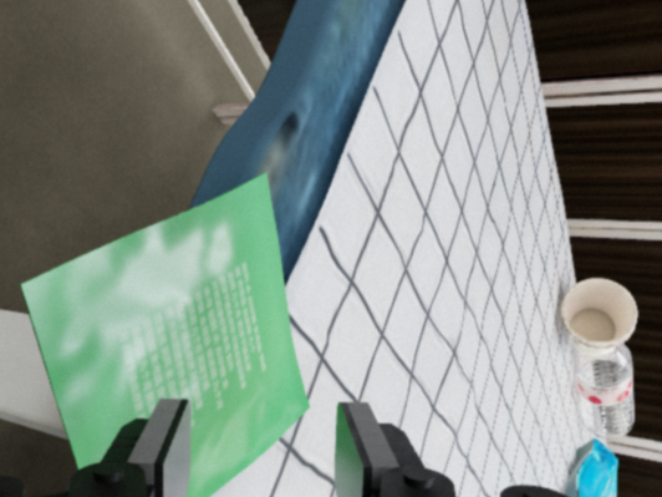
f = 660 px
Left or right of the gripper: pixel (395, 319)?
Right, as far as I can tell.
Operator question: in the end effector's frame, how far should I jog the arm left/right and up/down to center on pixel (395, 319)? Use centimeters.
Aligning the claw with pixel (395, 319) in the end effector's frame takes 6.5 centimeters right and 1.1 centimeters down.
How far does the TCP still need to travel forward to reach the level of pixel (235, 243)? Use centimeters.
Roughly 6.1 centimeters ahead of the tips.
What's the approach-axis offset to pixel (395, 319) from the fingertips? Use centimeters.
Approximately 17.9 centimeters.
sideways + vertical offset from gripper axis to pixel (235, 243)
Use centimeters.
The gripper should go 0.9 centimeters left and 4.1 centimeters up.
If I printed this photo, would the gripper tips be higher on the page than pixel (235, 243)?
No.
